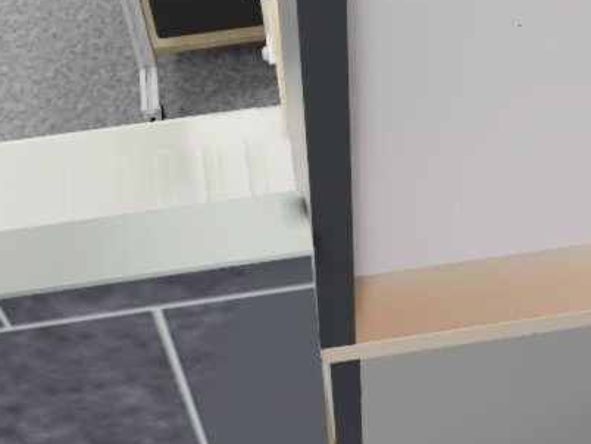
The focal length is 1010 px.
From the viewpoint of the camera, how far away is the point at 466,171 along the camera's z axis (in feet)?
1.159

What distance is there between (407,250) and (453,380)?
0.066 meters

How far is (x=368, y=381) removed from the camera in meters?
0.411

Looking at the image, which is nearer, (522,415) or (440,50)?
(440,50)

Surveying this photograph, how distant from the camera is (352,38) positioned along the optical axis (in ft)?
0.965

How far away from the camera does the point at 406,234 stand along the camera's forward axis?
15.00 inches

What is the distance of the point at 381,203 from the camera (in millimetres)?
363

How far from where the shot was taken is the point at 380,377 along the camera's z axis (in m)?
0.409

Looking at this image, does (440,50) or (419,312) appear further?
(419,312)

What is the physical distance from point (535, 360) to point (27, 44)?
1.071 m

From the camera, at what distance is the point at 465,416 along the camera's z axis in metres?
0.453

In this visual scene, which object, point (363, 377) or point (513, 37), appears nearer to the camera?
point (513, 37)

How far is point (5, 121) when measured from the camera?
126.8 centimetres

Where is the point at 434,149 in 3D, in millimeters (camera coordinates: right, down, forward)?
(47, -25, 341)

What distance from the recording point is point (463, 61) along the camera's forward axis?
308 mm

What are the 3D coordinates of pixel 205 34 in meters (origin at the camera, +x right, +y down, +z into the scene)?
(-0.107, -0.223, 1.209)

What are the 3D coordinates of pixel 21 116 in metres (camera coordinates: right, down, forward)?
(-0.341, -0.131, 1.271)

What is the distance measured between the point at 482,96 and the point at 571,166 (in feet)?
0.187

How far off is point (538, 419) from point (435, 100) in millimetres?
207

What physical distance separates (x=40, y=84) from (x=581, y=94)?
106.7cm

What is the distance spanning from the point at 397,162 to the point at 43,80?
3.401 feet

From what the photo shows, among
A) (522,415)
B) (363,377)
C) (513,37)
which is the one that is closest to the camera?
(513,37)

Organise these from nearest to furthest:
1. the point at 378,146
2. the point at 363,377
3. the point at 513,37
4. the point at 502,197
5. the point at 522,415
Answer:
the point at 513,37
the point at 378,146
the point at 502,197
the point at 363,377
the point at 522,415
